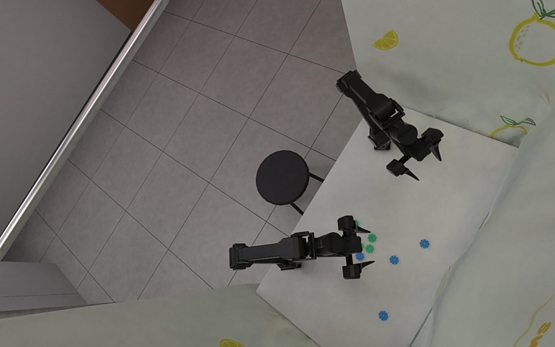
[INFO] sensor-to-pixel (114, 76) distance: 0.6 m
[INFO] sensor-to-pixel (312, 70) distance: 2.5 m
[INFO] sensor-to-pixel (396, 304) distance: 1.2 m
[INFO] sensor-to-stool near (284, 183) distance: 1.8 m
